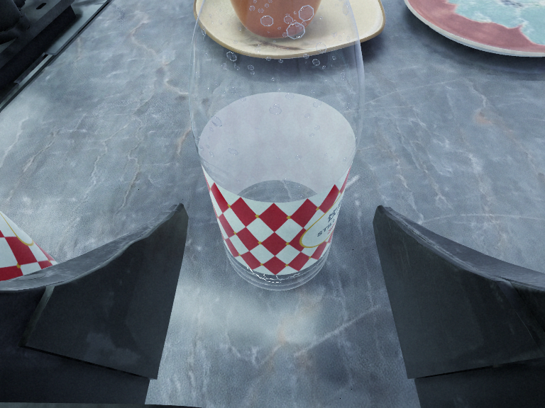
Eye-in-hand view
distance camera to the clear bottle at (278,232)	0.13 metres.
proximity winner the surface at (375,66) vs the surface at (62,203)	The surface at (62,203).
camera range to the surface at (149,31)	0.40 metres.
